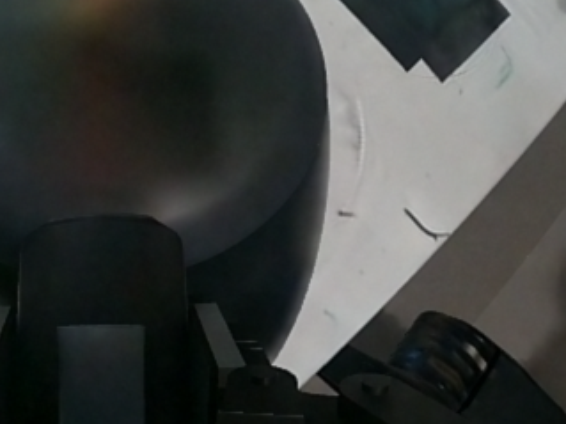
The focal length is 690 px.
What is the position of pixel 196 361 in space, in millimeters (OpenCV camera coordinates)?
(-17, 30, 137)

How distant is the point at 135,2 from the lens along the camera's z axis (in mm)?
157

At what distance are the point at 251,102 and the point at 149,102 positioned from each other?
23 mm

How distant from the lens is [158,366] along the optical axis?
134mm

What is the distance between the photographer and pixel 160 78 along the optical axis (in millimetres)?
151

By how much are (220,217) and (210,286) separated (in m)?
0.021

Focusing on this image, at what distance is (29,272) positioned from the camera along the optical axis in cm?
13.7

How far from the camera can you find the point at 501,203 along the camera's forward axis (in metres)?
1.394

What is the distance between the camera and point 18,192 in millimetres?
139

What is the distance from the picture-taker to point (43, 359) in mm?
130

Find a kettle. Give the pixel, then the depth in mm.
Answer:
(64, 135), 142 mm

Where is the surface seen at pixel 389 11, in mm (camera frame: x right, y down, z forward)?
(81, -144, 490)

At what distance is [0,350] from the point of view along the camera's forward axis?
119 millimetres

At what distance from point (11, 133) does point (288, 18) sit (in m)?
0.075
